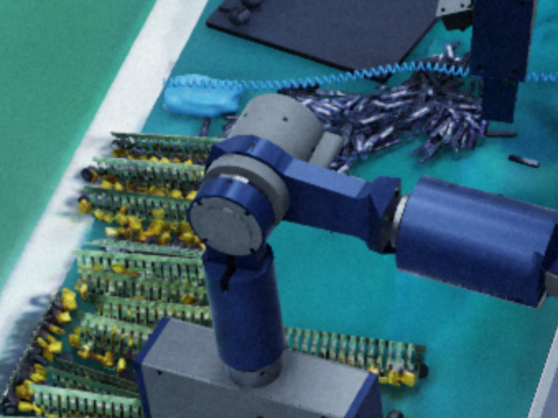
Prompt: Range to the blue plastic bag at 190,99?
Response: 2.15 meters

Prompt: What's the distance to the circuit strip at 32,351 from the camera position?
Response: 1.96 meters

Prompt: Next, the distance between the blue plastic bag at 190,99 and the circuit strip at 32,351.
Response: 0.30 meters

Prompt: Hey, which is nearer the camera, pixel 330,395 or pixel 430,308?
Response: Pixel 330,395

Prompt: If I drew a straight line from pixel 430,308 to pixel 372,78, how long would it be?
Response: 0.28 meters

